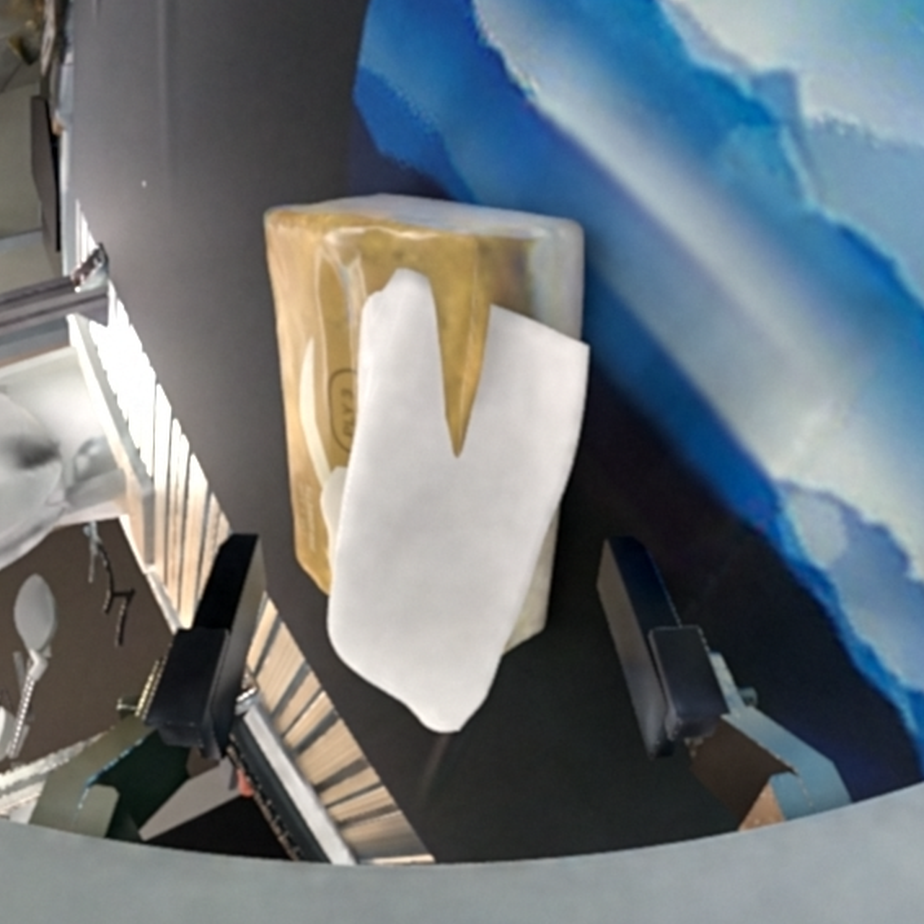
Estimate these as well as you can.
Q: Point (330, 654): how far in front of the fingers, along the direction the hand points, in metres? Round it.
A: 0.17
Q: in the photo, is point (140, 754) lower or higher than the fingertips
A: lower
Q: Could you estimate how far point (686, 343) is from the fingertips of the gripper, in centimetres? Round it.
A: 8
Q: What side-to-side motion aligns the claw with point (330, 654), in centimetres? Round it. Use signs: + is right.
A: -6
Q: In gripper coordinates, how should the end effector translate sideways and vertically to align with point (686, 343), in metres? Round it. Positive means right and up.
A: (0.06, 0.05)
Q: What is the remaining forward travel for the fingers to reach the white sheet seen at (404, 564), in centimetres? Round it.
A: 1
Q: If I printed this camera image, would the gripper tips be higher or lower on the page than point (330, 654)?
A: higher
